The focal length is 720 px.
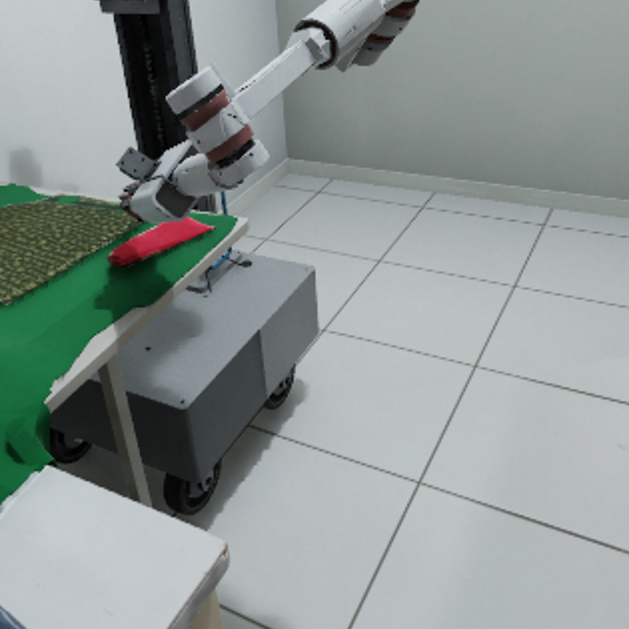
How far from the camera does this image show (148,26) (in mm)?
1426

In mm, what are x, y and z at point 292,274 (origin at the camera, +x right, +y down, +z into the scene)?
(-57, -101, 1721)

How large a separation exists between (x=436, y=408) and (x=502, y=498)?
314 mm

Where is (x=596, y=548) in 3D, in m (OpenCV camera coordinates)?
(0.563, 0.465, 1.550)

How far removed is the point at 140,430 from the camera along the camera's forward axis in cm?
143.5

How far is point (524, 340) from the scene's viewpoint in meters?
2.134

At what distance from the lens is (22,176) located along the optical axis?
186.1cm

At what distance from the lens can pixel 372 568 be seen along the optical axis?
1.525 metres

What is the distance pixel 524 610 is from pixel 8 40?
1727mm

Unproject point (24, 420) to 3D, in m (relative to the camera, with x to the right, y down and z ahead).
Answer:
(-0.272, 0.097, 0.664)

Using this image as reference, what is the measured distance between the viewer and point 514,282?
2393 mm

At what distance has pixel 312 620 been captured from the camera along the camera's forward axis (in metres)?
1.434

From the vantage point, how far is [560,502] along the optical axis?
1.649m

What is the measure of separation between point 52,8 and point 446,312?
144.0 centimetres

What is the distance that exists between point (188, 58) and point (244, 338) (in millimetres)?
612

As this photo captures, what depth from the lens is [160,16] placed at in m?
1.359
